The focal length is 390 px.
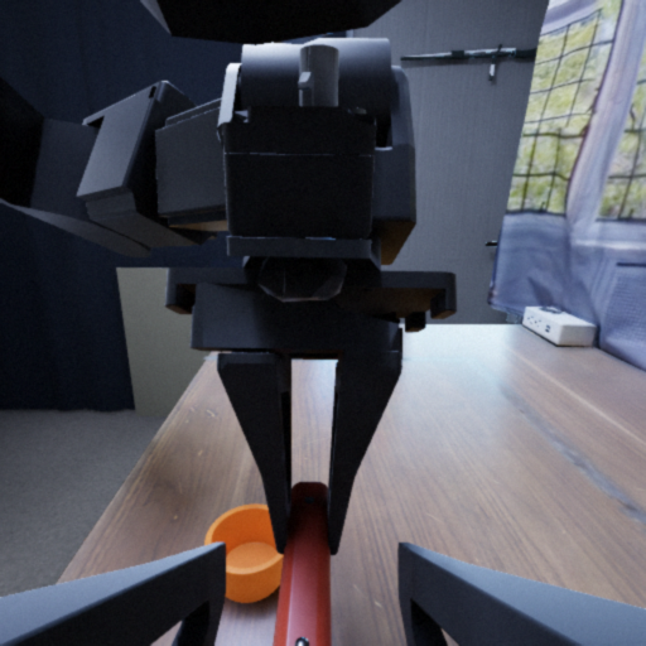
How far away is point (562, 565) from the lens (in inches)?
11.62

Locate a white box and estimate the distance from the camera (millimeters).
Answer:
[555, 327], 768 millimeters

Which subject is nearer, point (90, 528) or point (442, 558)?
point (442, 558)

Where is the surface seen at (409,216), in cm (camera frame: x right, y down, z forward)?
(3.1, -3.8, 14.1)

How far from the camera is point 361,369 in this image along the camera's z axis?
128mm

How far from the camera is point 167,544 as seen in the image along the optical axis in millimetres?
308

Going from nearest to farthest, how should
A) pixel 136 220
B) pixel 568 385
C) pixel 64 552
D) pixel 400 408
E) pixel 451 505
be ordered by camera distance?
pixel 136 220 → pixel 451 505 → pixel 400 408 → pixel 568 385 → pixel 64 552

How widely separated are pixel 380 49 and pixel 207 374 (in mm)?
543

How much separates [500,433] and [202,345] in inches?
17.31

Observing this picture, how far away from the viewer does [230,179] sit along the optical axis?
2.54 inches

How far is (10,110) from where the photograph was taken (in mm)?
317

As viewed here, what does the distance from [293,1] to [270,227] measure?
5.2 centimetres

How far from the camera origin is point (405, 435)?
0.460 meters

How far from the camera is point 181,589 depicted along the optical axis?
0.236 ft

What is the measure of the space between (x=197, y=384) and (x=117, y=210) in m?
0.338

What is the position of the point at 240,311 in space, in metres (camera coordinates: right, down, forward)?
(-0.028, -0.004, 0.131)

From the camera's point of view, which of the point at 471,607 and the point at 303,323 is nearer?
the point at 471,607

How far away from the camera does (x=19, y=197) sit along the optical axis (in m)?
0.337
